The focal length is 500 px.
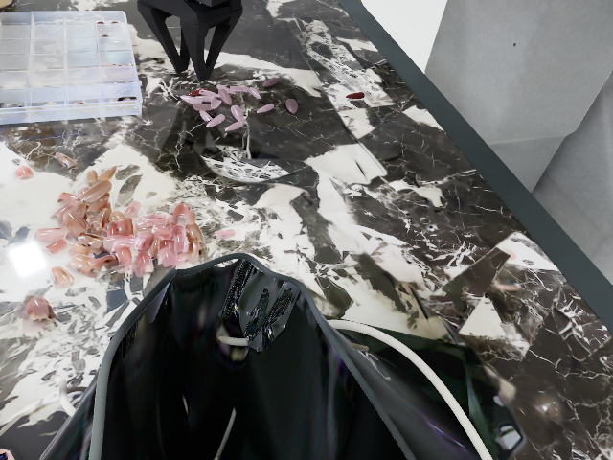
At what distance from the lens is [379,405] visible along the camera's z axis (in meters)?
0.238

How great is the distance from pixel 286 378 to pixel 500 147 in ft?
1.788

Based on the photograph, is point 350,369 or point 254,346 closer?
point 350,369

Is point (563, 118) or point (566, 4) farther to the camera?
point (563, 118)

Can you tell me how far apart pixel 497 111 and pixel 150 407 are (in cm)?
55.2

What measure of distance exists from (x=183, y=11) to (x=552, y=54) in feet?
1.386

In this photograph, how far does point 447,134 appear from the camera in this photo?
537 millimetres

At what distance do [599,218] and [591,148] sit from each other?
10.5 cm

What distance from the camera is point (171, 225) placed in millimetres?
393

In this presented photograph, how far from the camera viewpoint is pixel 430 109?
56.8 cm

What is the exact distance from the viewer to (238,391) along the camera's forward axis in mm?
279

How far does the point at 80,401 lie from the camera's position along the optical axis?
0.751 ft

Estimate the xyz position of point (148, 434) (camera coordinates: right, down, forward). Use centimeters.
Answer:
(-7.9, 10.3, 25.3)

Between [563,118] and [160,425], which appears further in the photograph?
[563,118]

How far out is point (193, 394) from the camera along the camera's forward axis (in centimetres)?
28.1

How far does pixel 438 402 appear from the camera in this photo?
1.022 ft

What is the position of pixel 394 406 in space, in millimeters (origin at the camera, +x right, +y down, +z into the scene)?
(44, 90, 255)
